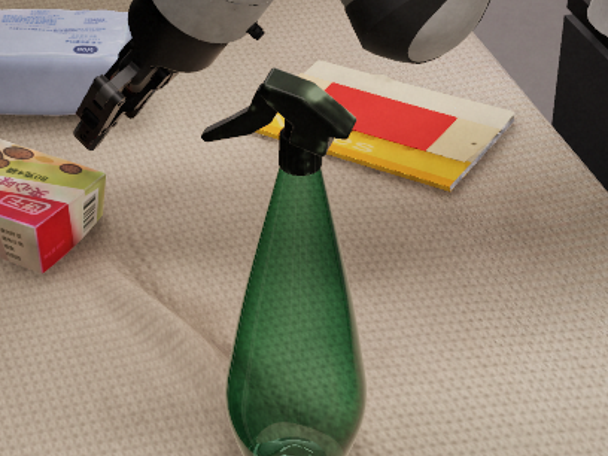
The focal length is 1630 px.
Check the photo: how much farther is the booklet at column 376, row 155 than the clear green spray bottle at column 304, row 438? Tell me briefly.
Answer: Close to 0.40 metres.
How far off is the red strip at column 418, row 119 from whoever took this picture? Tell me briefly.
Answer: Close to 1.54 metres.
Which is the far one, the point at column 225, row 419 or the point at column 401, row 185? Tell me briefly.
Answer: The point at column 401, row 185 is more distant.
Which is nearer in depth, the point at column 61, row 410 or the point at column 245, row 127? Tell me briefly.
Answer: The point at column 245, row 127 is closest.
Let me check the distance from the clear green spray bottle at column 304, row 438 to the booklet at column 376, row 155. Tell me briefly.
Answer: I get 0.46 metres.
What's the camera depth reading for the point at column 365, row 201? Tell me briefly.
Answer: That's 1.44 metres.
